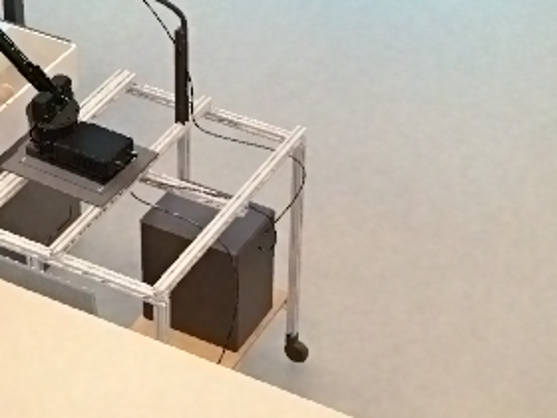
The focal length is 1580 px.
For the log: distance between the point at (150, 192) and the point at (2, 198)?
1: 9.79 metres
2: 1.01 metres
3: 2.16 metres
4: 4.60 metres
2

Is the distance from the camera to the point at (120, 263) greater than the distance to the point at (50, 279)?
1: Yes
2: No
1

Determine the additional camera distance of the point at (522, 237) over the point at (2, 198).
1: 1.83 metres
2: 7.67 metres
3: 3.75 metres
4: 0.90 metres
4

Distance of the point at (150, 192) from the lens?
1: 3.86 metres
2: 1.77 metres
1

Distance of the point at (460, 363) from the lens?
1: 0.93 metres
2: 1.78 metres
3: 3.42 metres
3

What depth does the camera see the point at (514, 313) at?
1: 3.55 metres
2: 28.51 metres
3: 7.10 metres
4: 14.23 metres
1

